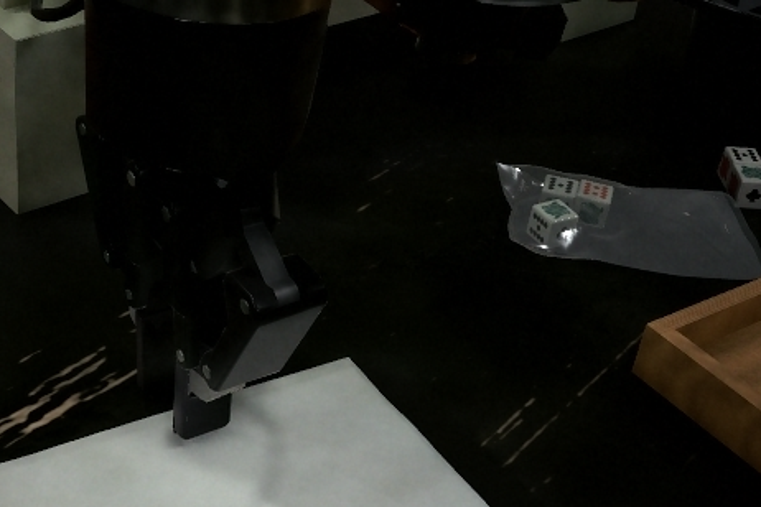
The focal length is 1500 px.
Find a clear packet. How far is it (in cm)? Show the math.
Location: (656, 239)
Edge pixels: (510, 207), (757, 241)
Span in the image = √((757 − 510)² + (241 − 207)²) = 249 px
Real span ≈ 11.4 cm
Depth = focal length × real span / span in the image = 1500 × 11.4 / 249 = 68.7 cm
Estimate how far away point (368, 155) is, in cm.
74.4
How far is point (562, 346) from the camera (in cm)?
63.5
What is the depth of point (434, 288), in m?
0.660
